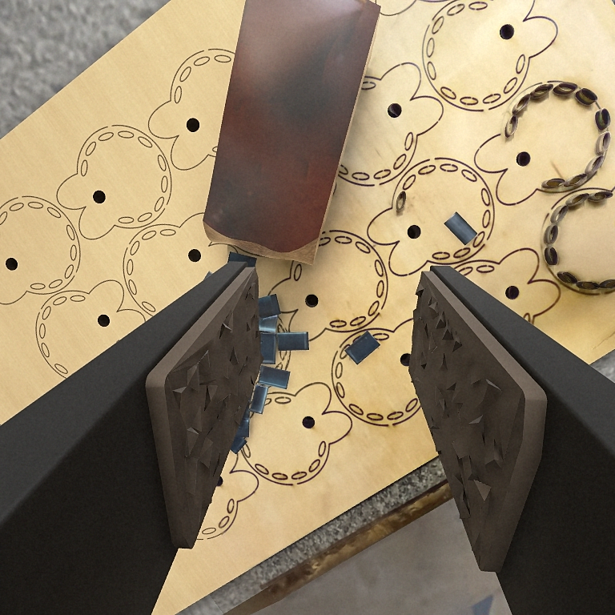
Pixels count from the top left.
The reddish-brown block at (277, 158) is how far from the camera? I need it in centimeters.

Somewhere near 21.7 cm.

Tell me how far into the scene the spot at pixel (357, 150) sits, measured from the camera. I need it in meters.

Somewhere near 0.281 m.

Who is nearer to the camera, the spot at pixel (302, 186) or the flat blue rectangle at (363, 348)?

The spot at pixel (302, 186) is in front.

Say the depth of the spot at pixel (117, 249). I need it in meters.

Approximately 0.300 m.

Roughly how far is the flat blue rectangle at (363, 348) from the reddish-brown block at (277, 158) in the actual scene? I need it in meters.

0.157 m or so.

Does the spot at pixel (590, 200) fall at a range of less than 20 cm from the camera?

Nope.

